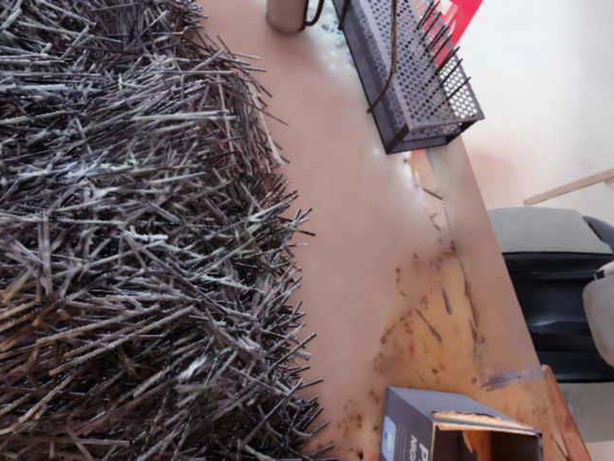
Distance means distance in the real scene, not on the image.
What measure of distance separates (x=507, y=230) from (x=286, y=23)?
0.726m

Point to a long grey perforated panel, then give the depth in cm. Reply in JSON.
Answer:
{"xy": [376, 30], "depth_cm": 43.3}

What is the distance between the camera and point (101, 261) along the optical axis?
0.729 ft

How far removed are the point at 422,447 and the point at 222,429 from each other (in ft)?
0.715

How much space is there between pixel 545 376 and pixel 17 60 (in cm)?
88.4

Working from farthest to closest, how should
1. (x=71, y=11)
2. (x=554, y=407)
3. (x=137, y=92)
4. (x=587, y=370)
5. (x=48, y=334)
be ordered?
1. (x=587, y=370)
2. (x=554, y=407)
3. (x=71, y=11)
4. (x=137, y=92)
5. (x=48, y=334)

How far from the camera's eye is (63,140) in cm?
30.2

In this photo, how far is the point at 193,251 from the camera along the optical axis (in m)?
0.269

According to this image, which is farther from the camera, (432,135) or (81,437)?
(432,135)

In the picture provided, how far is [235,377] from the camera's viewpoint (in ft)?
0.843

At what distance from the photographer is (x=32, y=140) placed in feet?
0.908

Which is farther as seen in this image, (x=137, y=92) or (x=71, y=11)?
(x=71, y=11)

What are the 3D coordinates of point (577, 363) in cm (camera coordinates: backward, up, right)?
(-68.2, -34.1, 69.2)

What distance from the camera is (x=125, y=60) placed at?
13.13 inches

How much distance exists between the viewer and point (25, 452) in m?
0.236

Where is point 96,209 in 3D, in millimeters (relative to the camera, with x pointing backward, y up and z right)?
(-247, 20, -205)

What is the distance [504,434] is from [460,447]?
0.084 metres

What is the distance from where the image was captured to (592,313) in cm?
42.7
